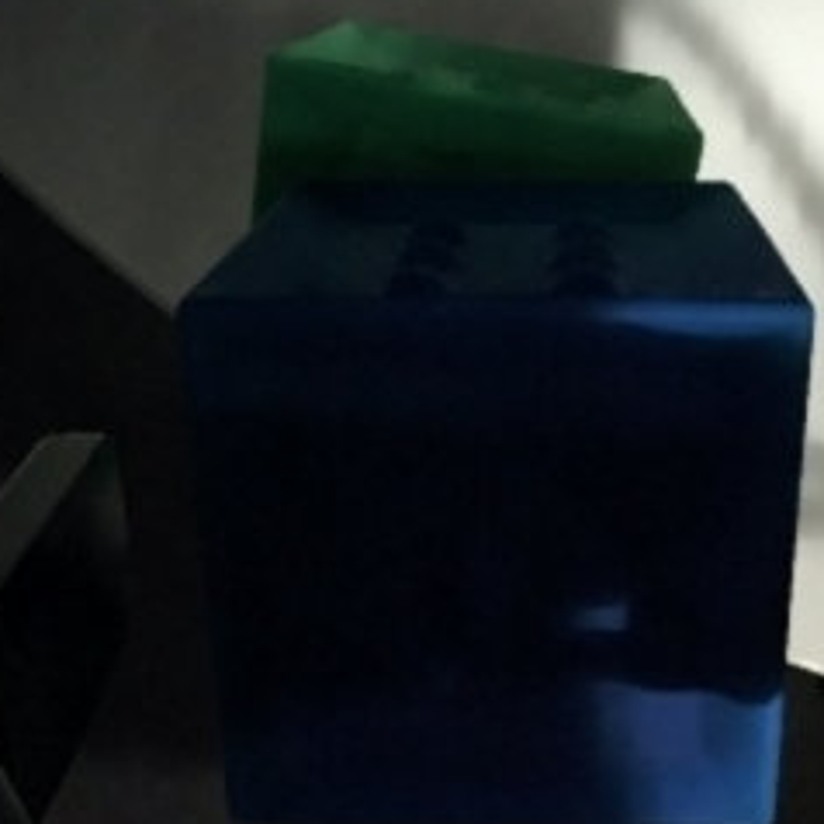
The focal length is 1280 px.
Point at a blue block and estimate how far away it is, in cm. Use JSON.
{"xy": [420, 552], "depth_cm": 11.7}
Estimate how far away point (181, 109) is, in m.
0.260
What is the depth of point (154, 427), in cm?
109.1
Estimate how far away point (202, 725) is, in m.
1.215
